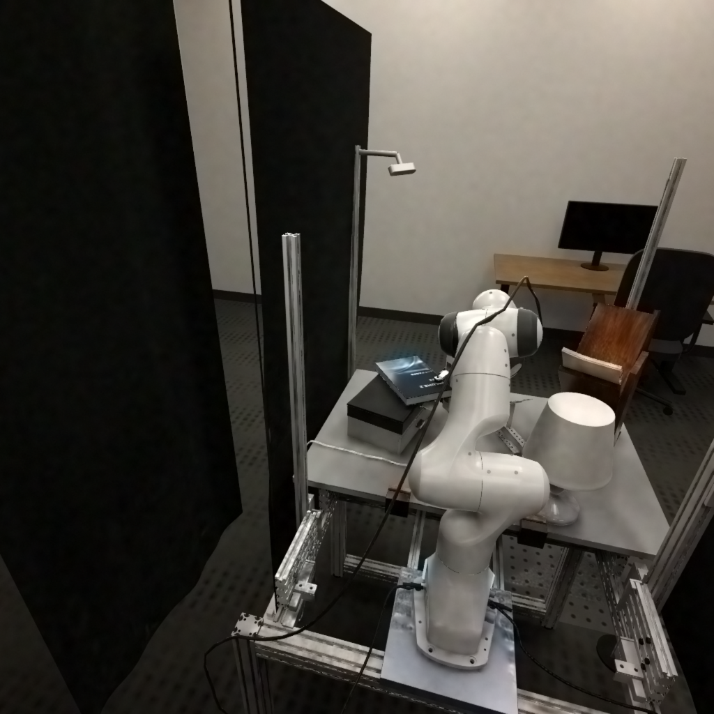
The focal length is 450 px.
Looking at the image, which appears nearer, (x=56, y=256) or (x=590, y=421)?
(x=56, y=256)

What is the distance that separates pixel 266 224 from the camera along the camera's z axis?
97.7cm

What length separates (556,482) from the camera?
97.2 cm

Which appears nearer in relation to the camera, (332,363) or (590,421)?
(590,421)

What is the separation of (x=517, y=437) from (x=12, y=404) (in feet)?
3.978

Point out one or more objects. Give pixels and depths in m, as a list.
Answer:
- grey box (383, 421): 1.240 m
- table lamp (588, 434): 0.924 m
- thin black cord (551, 673): 0.845 m
- blue book (412, 381): 1.329 m
- white rectangular slab (601, 369): 1.036 m

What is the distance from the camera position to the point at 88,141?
701mm

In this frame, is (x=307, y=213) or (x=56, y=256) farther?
(x=307, y=213)

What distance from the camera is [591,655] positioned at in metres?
1.624

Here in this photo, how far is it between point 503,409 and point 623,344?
58.4 cm

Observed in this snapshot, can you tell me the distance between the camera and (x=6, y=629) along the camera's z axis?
1654 millimetres

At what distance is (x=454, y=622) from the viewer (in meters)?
0.868

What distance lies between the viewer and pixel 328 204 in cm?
131.0

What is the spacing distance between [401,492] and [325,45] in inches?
44.41

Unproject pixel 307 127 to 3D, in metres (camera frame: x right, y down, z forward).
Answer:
(-0.120, -0.559, 1.091)

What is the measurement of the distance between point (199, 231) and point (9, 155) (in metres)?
0.432

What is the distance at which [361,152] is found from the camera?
1443 mm

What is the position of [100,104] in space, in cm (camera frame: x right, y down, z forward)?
(-40.6, -40.0, 71.1)
